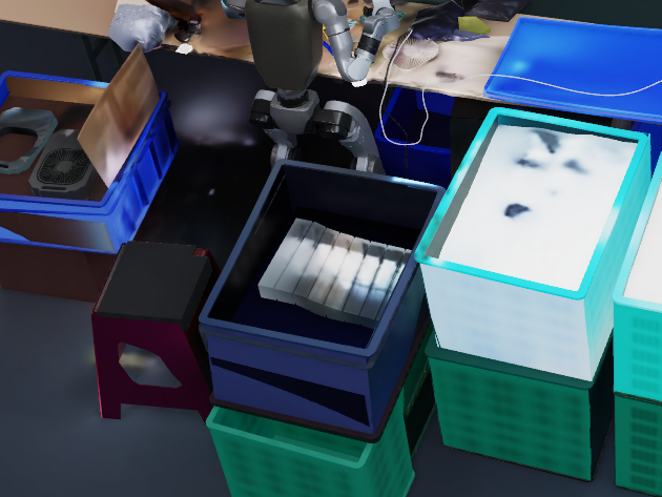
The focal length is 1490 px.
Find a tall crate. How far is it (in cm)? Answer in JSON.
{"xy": [546, 334], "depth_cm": 385.0}
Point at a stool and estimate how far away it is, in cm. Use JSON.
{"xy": [145, 290], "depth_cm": 439.0}
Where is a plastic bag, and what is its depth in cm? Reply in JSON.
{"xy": [136, 29], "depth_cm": 472.3}
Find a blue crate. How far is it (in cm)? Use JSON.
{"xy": [128, 216], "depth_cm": 465.3}
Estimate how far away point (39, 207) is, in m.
4.606
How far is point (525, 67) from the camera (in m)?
4.372
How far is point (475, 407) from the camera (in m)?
4.185
